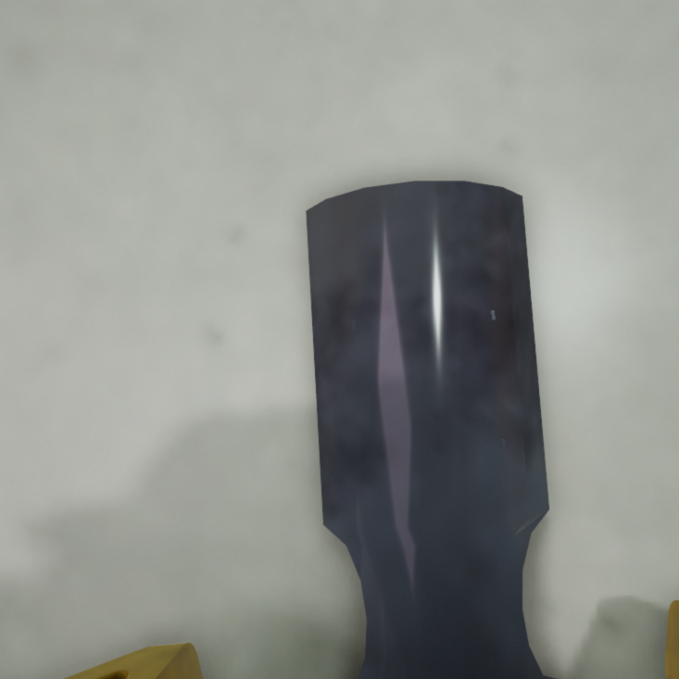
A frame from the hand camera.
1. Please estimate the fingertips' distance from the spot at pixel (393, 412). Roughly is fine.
3 centimeters
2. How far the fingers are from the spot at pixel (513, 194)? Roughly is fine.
7 centimeters
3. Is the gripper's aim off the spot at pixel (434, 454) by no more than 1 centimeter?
no
